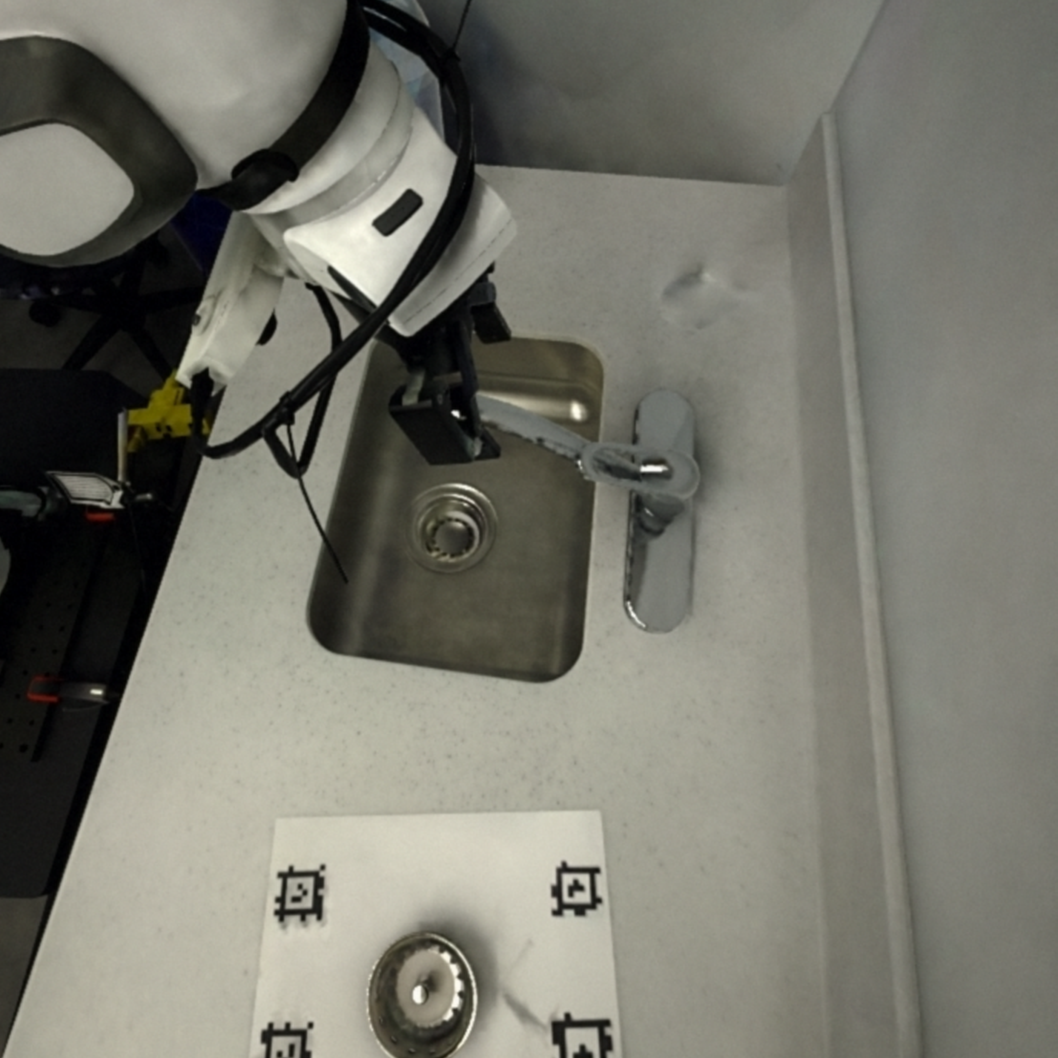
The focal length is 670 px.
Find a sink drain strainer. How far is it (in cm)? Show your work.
Pixel: (430, 988)
Edge pixels: (366, 999), (477, 999)
Size in the image = 477 − 366 = 111 px
Physical size ≈ 8.1 cm
Depth = focal length × physical size / size in the image = 670 × 8.1 / 111 = 48.9 cm
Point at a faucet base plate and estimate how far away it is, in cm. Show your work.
Pixel: (659, 591)
Edge pixels: (653, 634), (660, 519)
Size in the image = √((660 − 653)² + (634 − 519)²) = 115 px
Physical size ≈ 10.9 cm
Depth = focal length × physical size / size in the image = 670 × 10.9 / 115 = 63.5 cm
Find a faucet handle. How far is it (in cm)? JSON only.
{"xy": [682, 476], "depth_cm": 56.8}
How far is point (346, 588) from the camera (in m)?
0.785
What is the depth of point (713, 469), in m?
0.680
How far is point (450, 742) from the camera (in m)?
0.590
